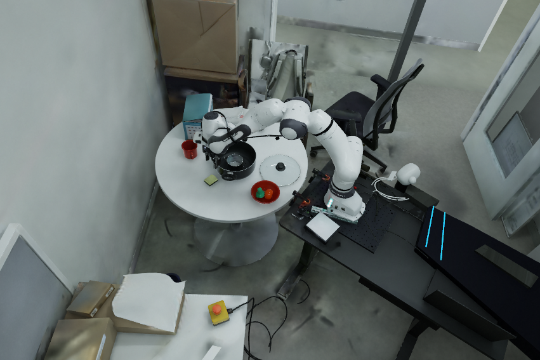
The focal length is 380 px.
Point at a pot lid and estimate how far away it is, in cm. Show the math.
Position in the image: (290, 169)
Edges: (262, 161), (298, 178)
Apparent size = √((298 - 262)² + (178 - 161)²) = 40 px
Physical size ≈ 24.0 cm
Distance = focal length · physical size / apparent size = 380 · 24.0 / 40 = 228.0 cm
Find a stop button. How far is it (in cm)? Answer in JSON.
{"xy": [217, 317], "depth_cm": 168.3}
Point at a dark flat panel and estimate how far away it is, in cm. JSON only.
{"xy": [483, 323], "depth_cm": 159.4}
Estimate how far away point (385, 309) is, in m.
2.645
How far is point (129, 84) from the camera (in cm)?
231.6
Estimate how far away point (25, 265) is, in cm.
133.5
